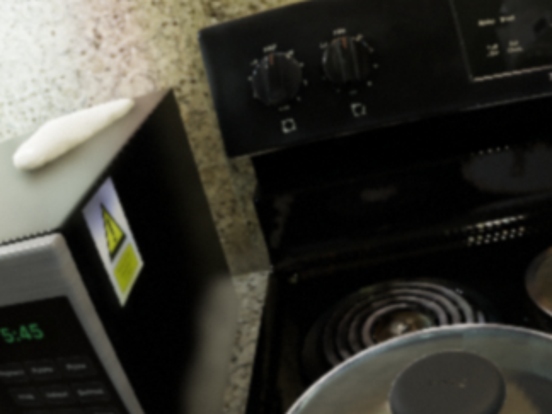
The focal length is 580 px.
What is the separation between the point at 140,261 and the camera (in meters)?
0.44

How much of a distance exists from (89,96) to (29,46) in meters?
0.10

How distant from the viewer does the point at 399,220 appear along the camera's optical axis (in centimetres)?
64.9

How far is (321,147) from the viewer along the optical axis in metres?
0.66

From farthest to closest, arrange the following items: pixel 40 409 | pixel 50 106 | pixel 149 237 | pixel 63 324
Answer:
pixel 50 106, pixel 149 237, pixel 40 409, pixel 63 324

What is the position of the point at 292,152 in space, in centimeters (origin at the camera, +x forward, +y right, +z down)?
(66.7, 1.9, -6.3)

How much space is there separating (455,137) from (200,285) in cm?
33.1

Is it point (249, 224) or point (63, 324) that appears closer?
point (63, 324)

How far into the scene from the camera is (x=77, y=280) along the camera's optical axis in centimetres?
32.8

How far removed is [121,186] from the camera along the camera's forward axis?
0.43 m

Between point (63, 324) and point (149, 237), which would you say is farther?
point (149, 237)

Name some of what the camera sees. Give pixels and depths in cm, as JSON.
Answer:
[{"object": "microwave", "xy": [84, 373], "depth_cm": 34.9}]

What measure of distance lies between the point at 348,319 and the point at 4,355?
0.32 m

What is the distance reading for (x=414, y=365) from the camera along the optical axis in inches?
10.19

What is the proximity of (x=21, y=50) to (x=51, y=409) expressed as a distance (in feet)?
1.64

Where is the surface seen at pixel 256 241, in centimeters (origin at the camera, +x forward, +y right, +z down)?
(78.0, -2.6, 4.6)

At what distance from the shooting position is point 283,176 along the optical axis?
2.236 feet

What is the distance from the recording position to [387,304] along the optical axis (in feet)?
1.80
